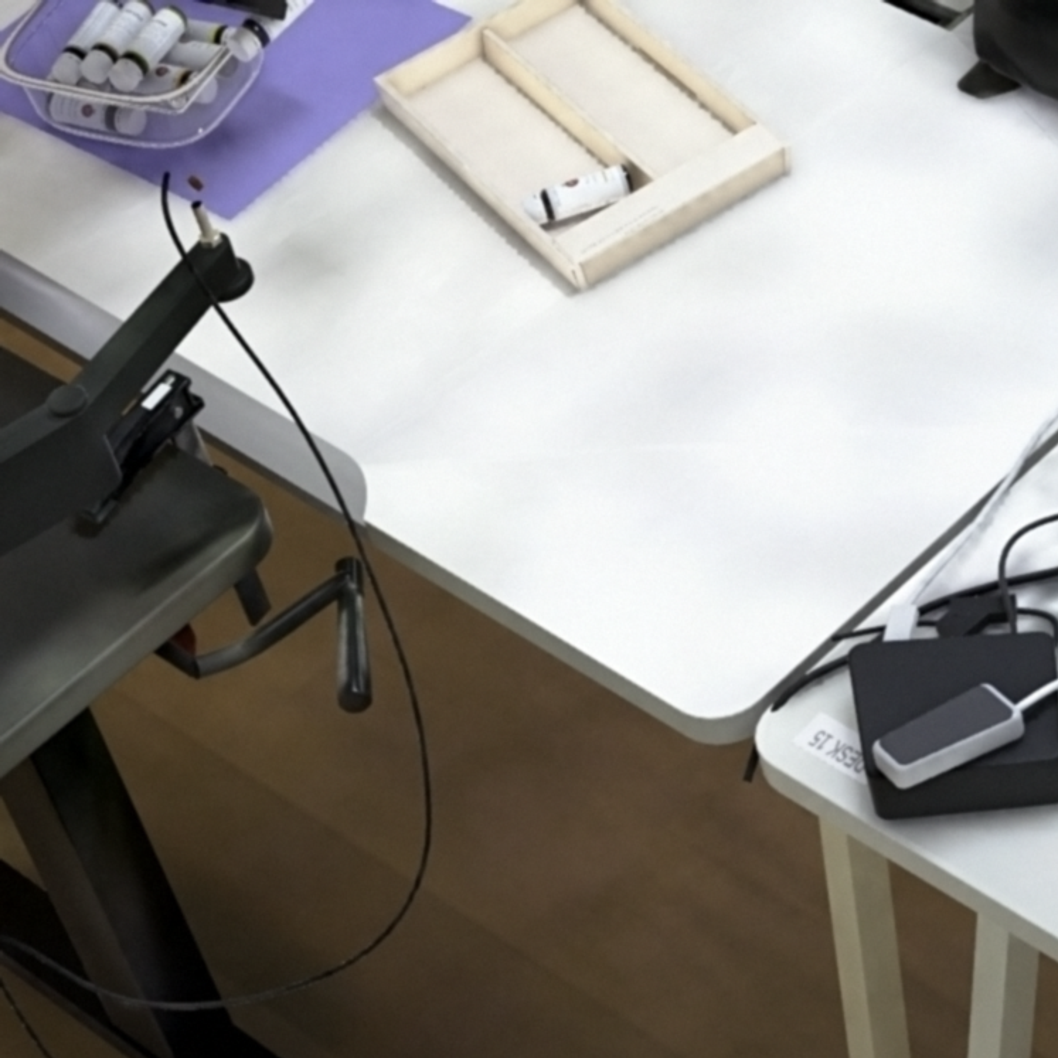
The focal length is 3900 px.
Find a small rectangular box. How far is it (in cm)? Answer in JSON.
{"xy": [953, 723], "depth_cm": 226.0}
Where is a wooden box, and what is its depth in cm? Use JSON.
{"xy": [571, 115], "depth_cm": 277.7}
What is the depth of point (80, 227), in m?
2.802
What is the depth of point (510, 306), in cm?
267.0
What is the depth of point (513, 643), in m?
3.462
